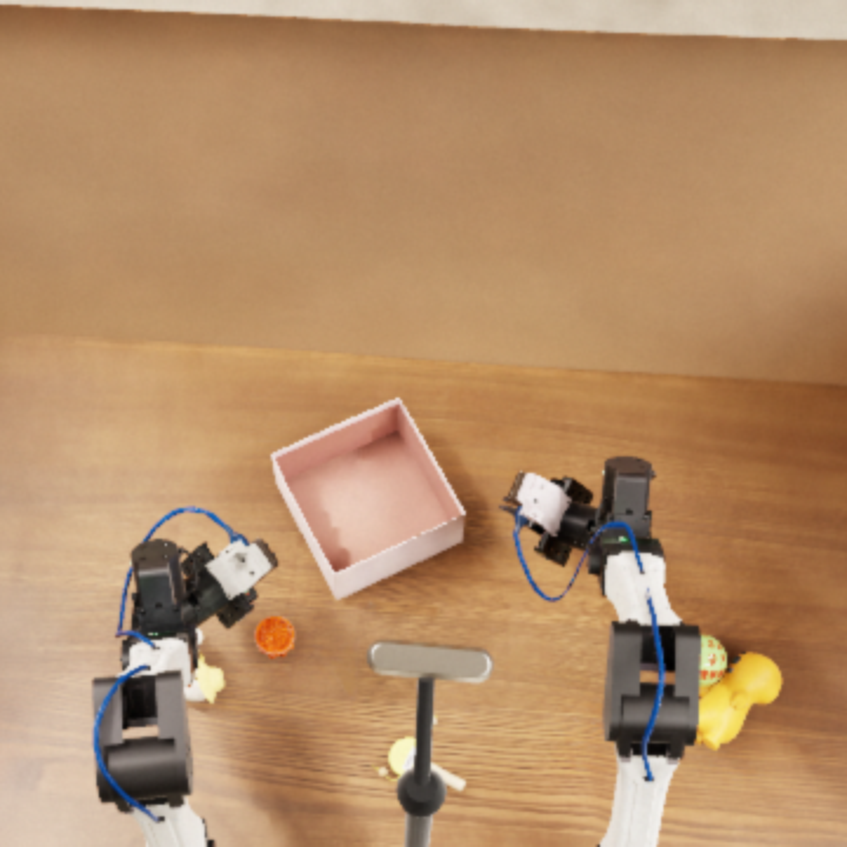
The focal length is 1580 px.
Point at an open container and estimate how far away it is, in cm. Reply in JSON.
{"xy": [396, 502], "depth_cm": 215.6}
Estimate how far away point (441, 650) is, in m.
1.104
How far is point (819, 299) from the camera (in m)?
2.038
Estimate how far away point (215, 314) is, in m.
2.197
